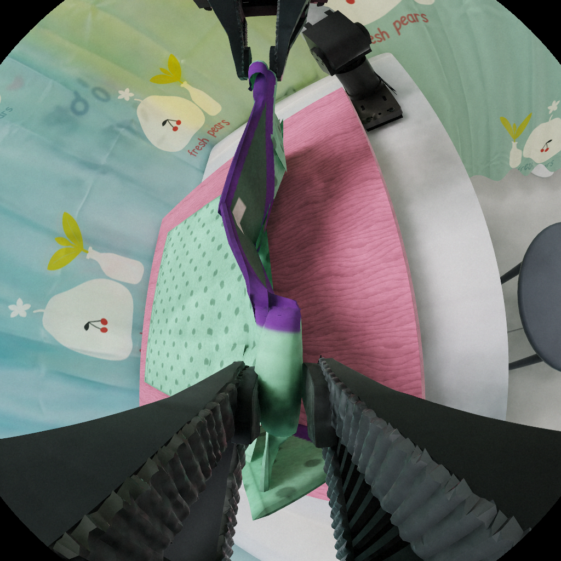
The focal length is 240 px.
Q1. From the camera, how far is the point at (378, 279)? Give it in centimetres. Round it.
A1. 17

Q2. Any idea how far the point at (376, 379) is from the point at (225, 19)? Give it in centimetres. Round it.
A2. 26

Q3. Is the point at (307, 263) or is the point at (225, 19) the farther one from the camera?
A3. point at (307, 263)

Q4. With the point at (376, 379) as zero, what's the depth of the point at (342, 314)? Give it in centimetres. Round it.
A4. 3

